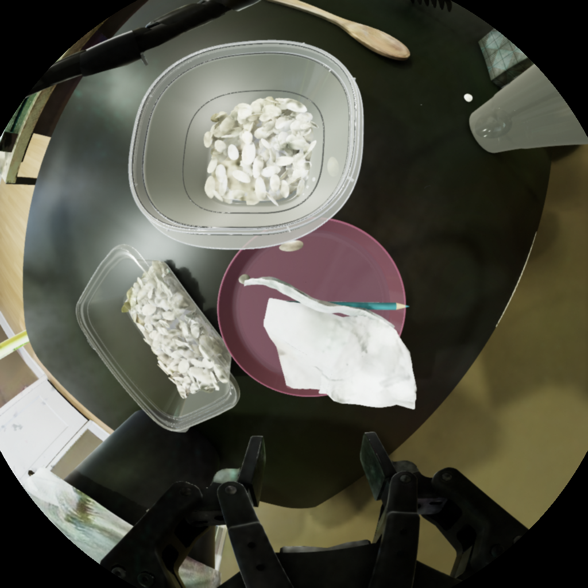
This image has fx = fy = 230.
> I need to know: is the napkin seen at (x=381, y=359) over 32 cm from the camera?
No.
> Which of the point at (x=469, y=327) and the point at (x=378, y=86) is at the front, depth-wise?
The point at (x=378, y=86).
> Which one is closer to the lens, the point at (x=272, y=493) or the blue pencil seen at (x=362, y=304), in this image?
The blue pencil seen at (x=362, y=304).
> Tell me the distance from the viewpoint to the point at (x=290, y=383).
About 24.0 cm.
> What's the distance from my viewpoint to the point at (x=154, y=349)?
About 23.2 cm.
> Tell me the distance from the camera to the point at (x=403, y=394).
About 18.2 cm.
> Tell me how far into the scene the point at (x=444, y=220) sits, measured from the camera.
About 20.5 cm.
> Tell me the distance between the napkin seen at (x=381, y=359) and the blue pencil seen at (x=362, y=304).
About 5.6 cm.
